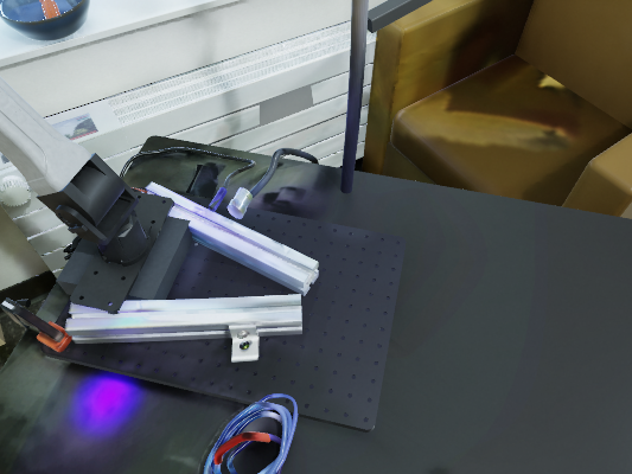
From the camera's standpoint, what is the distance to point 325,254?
0.782 meters

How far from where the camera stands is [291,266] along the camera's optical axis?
71.9cm

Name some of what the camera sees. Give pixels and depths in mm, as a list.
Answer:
- white ridged knob (16, 193): 1094 mm

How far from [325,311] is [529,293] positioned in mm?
309

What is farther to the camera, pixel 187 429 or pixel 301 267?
pixel 301 267

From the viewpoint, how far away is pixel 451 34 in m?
1.386

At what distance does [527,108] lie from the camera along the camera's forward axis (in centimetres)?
147.9

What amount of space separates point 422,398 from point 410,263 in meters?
0.211

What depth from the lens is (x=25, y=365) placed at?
693mm

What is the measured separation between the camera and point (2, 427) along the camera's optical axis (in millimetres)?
646

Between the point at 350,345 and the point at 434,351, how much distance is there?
118 millimetres

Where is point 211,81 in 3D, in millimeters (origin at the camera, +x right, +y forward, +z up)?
(-260, 1278, 389)

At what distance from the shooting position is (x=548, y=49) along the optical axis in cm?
152.9

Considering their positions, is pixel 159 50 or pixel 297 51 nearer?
pixel 159 50

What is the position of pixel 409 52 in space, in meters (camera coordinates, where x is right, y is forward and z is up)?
(0.247, 1.332, 0.485)

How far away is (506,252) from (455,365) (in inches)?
8.52

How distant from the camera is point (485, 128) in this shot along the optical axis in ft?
4.677

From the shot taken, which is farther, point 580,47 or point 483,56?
point 483,56
